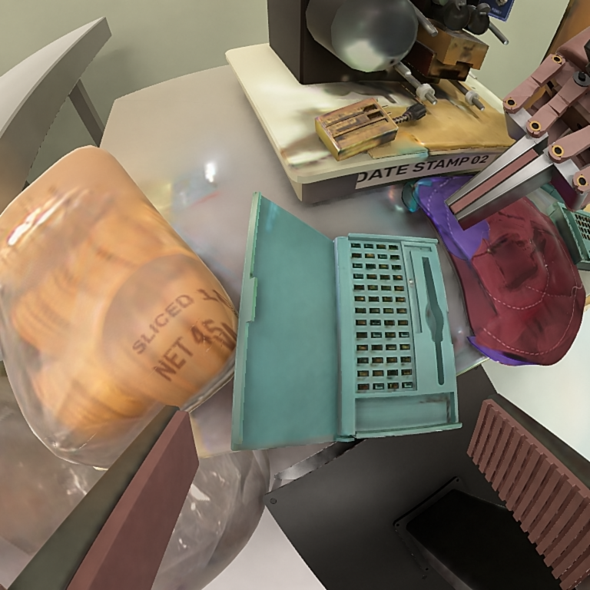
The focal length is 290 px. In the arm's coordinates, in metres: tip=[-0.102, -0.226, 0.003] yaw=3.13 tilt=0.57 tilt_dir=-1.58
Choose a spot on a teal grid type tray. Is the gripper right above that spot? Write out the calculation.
Teal grid type tray: at (560, 217)
Spot straight below the gripper: (321, 413)
Gap right in the image ≈ 0.251 m
Gap up in the image ≈ 0.150 m
Image right, in the arm's axes = (cos(yaw), sin(yaw)) = (cos(3.13), sin(3.13)) = (-1.000, 0.012)
Image up, in the arm's axes = (-sin(yaw), cos(yaw)) = (-0.012, -1.000)
Move = gap right · image right + gap up · image up = 0.251 · (-1.000, 0.012) + 0.150 · (-0.012, -1.000) = (-0.253, -0.147) m
Target = tip + move = (-0.102, -0.226) + (-0.253, -0.147) = (-0.355, -0.373) m
Length of the move = √((-0.253)² + (-0.147)²) = 0.293 m
Lined up (within 0.02 m)? 0.293 ≥ 0.02, so no
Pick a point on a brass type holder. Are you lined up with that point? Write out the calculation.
Brass type holder: at (346, 140)
Spot straight below the gripper: (321, 413)
Gap right in the image ≈ 0.014 m
Gap up in the image ≈ 0.131 m
Image right, in the arm's axes = (cos(yaw), sin(yaw)) = (cos(3.13), sin(3.13)) = (-1.000, 0.012)
Image up, in the arm's axes = (-sin(yaw), cos(yaw)) = (-0.012, -1.000)
Move = gap right · image right + gap up · image up = 0.014 · (-1.000, 0.012) + 0.131 · (-0.012, -1.000) = (-0.016, -0.131) m
Target = tip + move = (-0.102, -0.226) + (-0.016, -0.131) = (-0.118, -0.357) m
Length of the move = √((-0.016)² + (-0.131)²) = 0.132 m
Lined up (within 0.02 m)? 0.132 ≥ 0.02, so no
